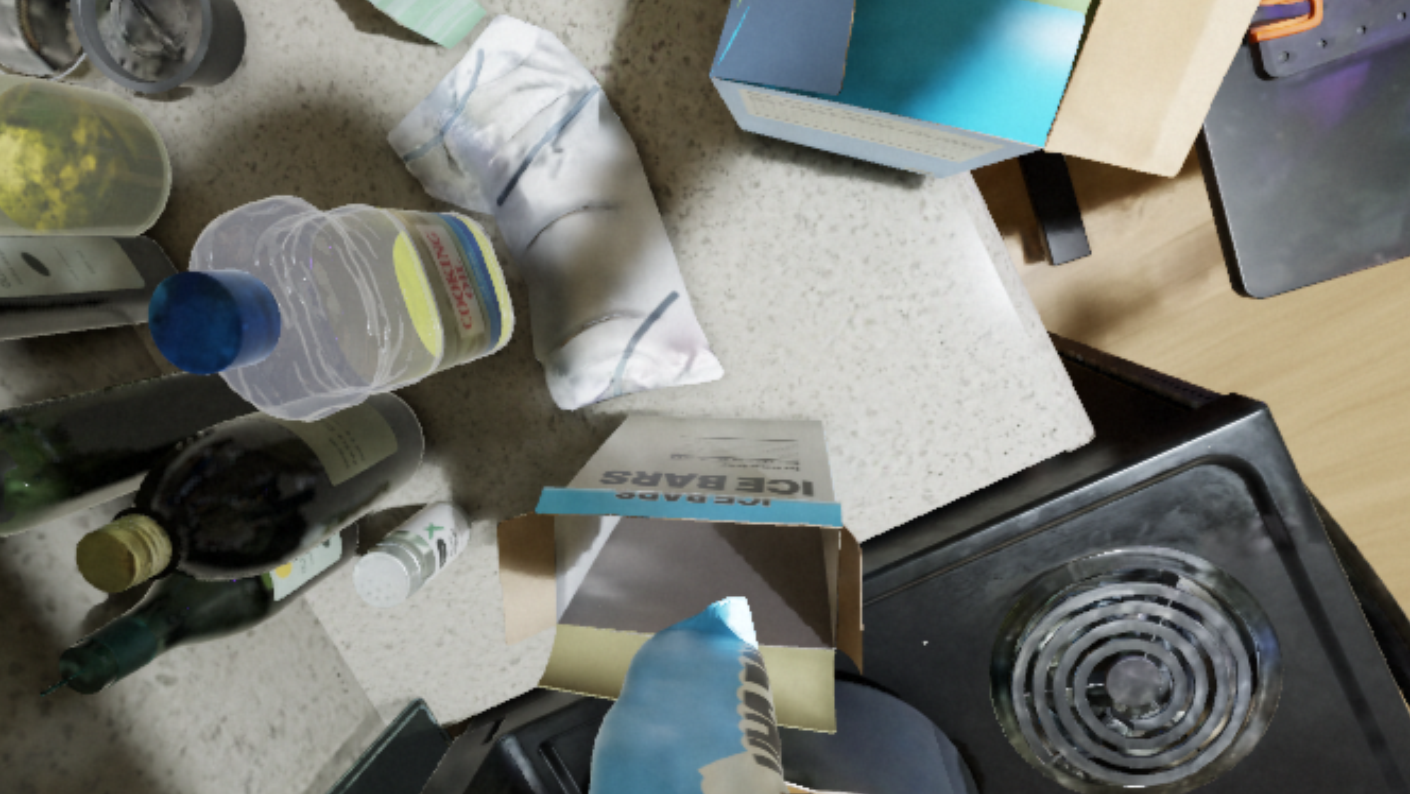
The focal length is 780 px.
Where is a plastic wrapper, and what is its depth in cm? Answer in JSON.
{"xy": [684, 729], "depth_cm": 17.0}
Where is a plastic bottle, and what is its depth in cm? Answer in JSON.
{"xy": [357, 285], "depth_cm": 37.1}
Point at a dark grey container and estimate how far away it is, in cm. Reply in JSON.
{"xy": [134, 3], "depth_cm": 51.6}
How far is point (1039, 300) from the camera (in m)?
1.356
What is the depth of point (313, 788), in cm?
57.0
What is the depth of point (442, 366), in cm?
46.8
